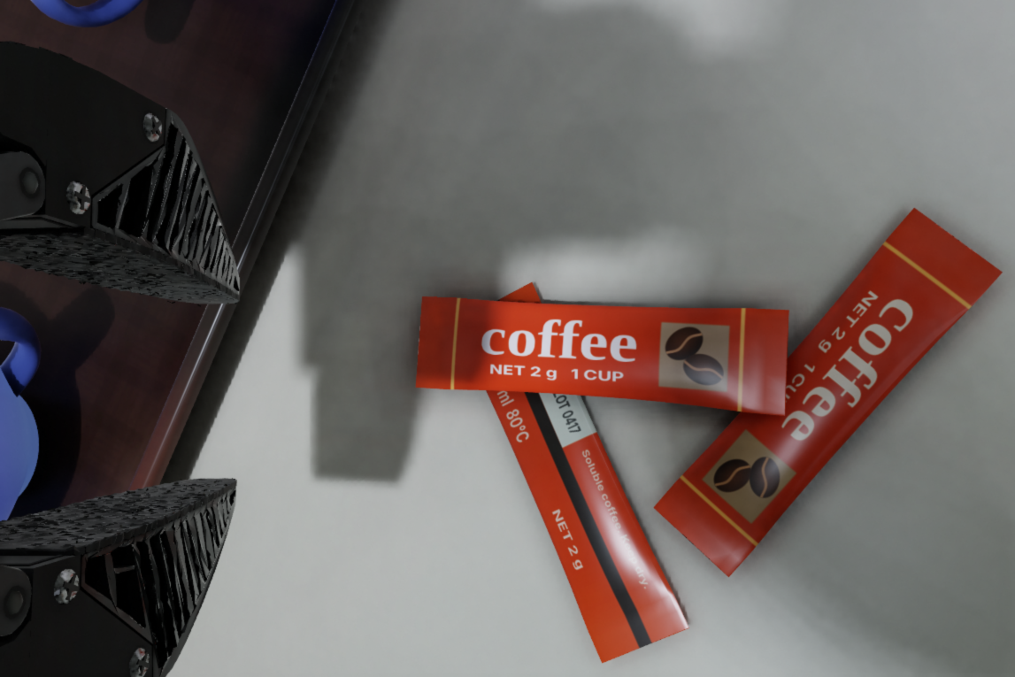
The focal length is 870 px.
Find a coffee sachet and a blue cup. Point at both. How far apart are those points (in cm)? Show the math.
Coffee sachet: at (481, 347), depth ≈ 23.1 cm
Blue cup: at (94, 13), depth ≈ 23.8 cm
Difference in the image plane ≈ 14.0 cm
Depth difference = 23.8 - 23.1 = 0.7 cm
Total distance = √(difference in the image plane² + depth difference²) = √(14.0² + 0.7²) = 14.0 cm
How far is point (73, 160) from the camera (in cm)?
12.3
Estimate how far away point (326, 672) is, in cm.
24.9
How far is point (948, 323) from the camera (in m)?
0.205
